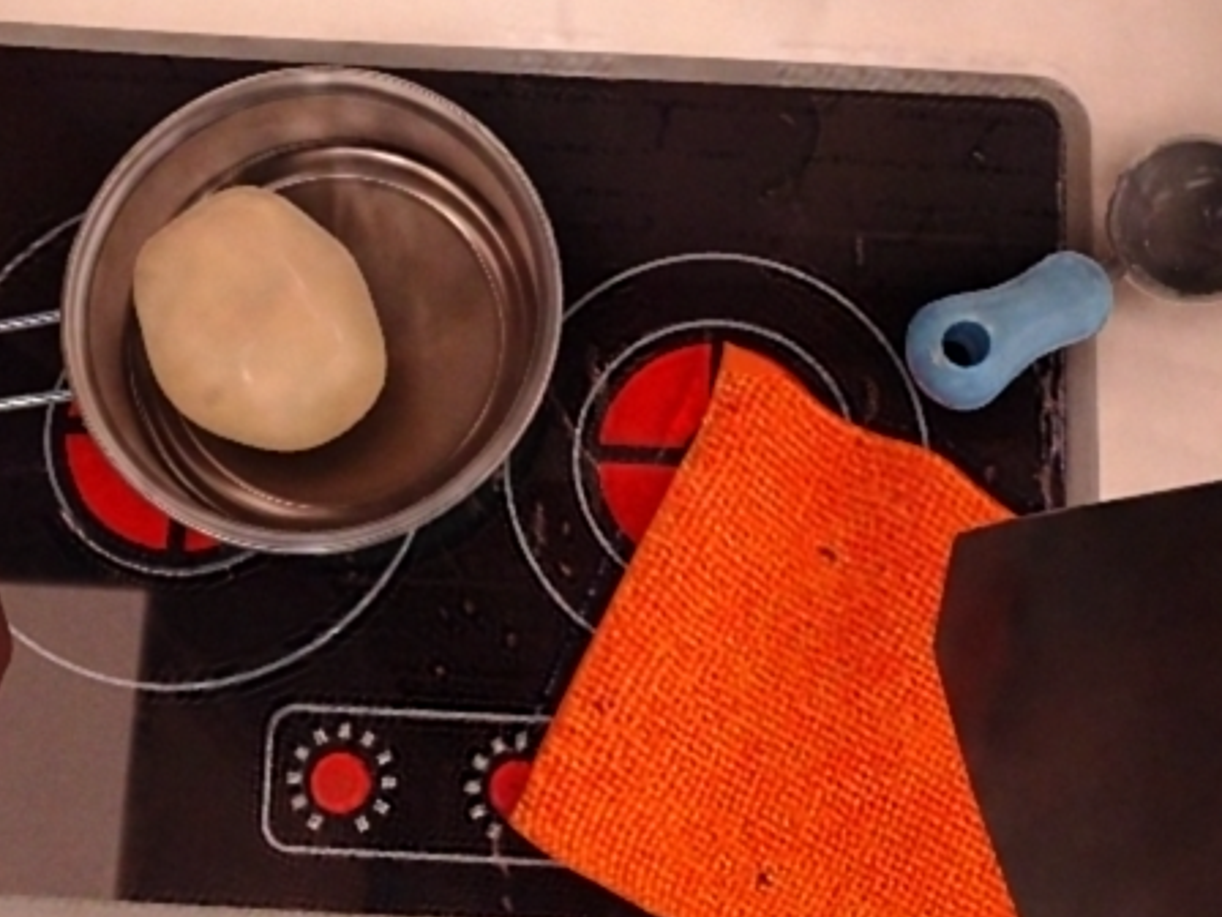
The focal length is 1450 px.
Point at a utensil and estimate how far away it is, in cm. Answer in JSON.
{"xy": [1201, 222], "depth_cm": 32.2}
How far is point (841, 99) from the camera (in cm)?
32.6
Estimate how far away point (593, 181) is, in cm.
32.2
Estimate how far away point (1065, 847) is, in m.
0.08
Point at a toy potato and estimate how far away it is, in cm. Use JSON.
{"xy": [279, 298], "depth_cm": 27.5}
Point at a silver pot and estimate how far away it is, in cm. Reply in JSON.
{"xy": [377, 173], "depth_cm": 31.9}
